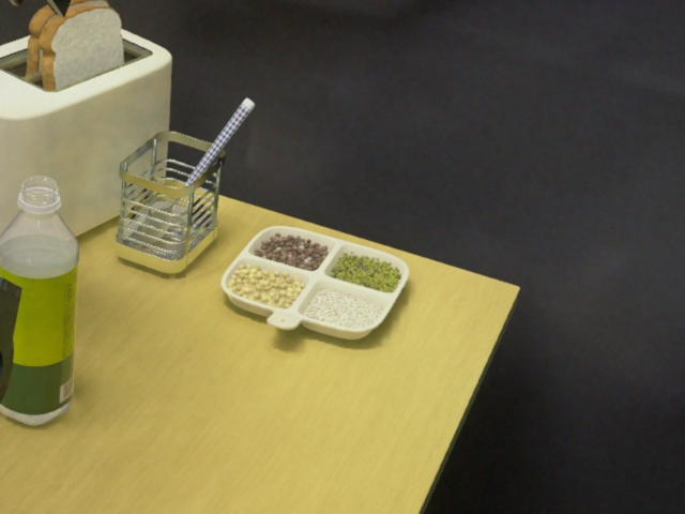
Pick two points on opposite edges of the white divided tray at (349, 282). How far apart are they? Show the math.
Real span ≈ 16.1 cm
Edge pixels: (232, 262), (391, 306)
Span in the image = √((391 - 232)² + (306 - 262)²) = 165 px
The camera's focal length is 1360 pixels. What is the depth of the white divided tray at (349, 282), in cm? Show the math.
Depth = focal length × real span / span in the image = 1360 × 16.1 / 165 = 132.7 cm
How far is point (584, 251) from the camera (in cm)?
142.6
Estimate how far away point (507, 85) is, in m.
1.42
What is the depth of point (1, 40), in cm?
160.1
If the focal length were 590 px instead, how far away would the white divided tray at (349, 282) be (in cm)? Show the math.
Depth = focal length × real span / span in the image = 590 × 16.1 / 165 = 57.6 cm
